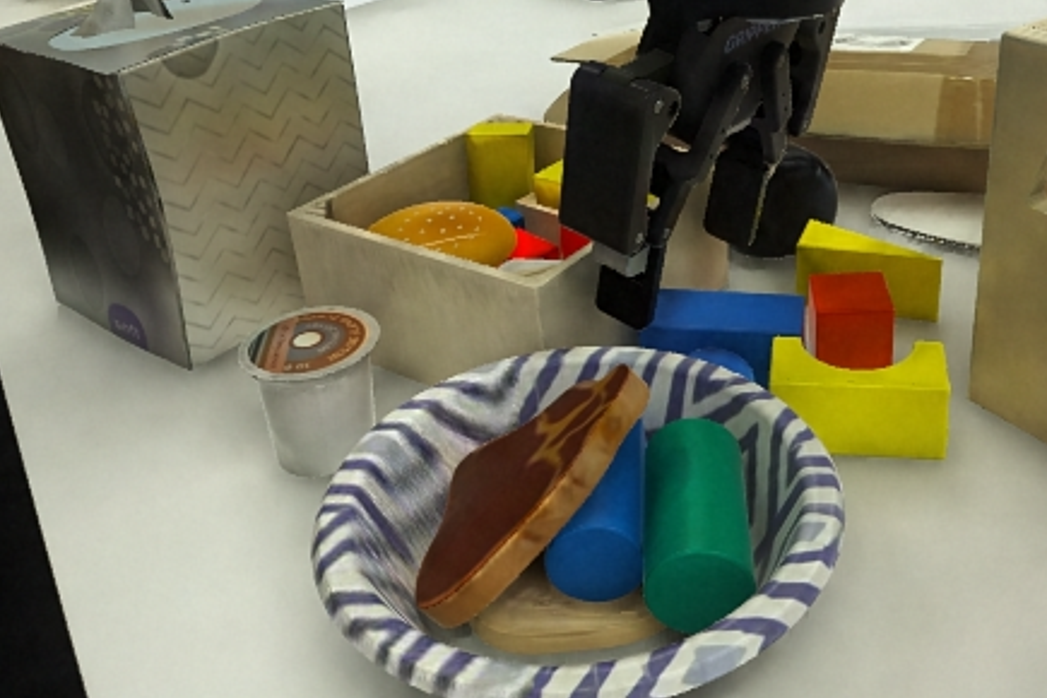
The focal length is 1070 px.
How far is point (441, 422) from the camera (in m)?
0.354
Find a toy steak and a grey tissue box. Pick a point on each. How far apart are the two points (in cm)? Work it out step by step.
Toy steak: at (574, 444), depth ≈ 31.0 cm
Grey tissue box: at (167, 217), depth ≈ 42.2 cm
Gap in the image plane ≈ 17.8 cm
Depth gap = 42.2 - 31.0 = 11.2 cm
Distance = sqrt(gap in the image plane^2 + depth gap^2) = sqrt(17.8^2 + 11.2^2) = 21.0 cm
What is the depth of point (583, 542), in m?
0.301
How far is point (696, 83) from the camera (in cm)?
34.2
